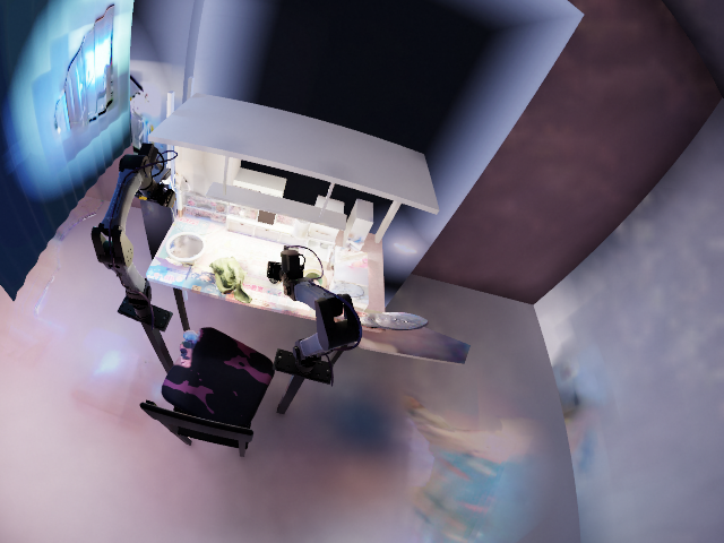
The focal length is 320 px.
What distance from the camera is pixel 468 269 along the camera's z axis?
8.311 feet

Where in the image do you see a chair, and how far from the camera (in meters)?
[227, 432], 0.772 meters

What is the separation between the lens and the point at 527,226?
2149mm

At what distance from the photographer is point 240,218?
1.295 m

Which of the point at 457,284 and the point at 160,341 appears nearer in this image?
the point at 160,341

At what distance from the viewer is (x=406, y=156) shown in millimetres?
1198

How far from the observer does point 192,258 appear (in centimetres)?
113.0

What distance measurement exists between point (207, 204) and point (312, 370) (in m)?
0.819

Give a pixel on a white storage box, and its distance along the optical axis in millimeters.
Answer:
(359, 229), 1412 millimeters

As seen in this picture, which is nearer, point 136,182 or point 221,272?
point 136,182

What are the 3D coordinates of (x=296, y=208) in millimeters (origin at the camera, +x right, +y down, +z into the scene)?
(-227, -219, 1092)

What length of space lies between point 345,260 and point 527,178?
135.1 centimetres

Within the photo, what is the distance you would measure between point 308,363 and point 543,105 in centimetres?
176.9

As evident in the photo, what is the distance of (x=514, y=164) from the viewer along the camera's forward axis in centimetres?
176.1

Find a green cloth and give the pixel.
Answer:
(225, 284)

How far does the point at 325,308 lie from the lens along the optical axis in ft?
2.492

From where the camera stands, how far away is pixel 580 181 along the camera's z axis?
1799mm

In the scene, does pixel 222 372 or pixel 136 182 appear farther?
pixel 222 372

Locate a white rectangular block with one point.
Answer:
(259,180)

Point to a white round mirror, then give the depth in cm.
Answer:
[179, 253], 111.8 cm

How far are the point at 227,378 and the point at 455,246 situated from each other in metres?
1.801

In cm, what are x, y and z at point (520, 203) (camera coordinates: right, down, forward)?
(108.9, -46.9, 198.6)
